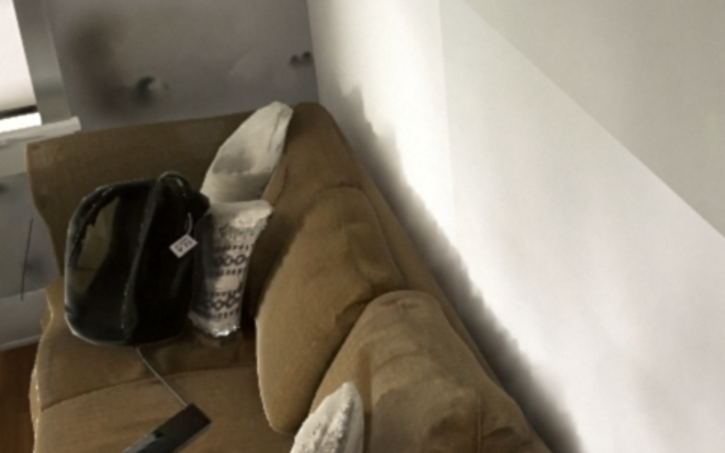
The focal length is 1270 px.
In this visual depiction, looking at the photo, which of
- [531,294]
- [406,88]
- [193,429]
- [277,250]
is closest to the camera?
[193,429]

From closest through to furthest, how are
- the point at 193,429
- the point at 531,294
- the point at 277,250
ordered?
the point at 193,429 < the point at 531,294 < the point at 277,250

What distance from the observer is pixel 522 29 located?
2.09m

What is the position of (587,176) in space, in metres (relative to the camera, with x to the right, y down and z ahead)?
(0.343, -0.076, 1.920)

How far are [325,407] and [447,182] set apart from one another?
0.66 m

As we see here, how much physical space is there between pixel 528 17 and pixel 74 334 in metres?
1.76

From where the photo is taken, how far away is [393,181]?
11.078 feet

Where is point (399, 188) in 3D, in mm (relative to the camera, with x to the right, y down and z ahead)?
(97, -98, 3319)

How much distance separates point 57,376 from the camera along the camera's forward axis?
10.474 feet

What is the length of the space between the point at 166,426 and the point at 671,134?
2.765ft

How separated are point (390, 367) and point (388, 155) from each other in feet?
3.13

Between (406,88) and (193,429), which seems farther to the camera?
(406,88)

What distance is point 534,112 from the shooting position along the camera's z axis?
2.11 meters

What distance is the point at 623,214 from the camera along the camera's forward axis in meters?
1.80

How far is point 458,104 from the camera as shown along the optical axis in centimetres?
258.1

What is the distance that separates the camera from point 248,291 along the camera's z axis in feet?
11.17

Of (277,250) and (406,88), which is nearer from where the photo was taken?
(406,88)

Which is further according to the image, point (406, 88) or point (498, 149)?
point (406, 88)

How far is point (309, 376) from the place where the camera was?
277.4 centimetres

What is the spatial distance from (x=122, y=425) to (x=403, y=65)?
1.05 metres

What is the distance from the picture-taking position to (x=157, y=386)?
10.197 ft

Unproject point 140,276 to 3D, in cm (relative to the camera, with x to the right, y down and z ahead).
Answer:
(-53.2, 12.0, 315.1)

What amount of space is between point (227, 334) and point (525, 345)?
1.08 meters
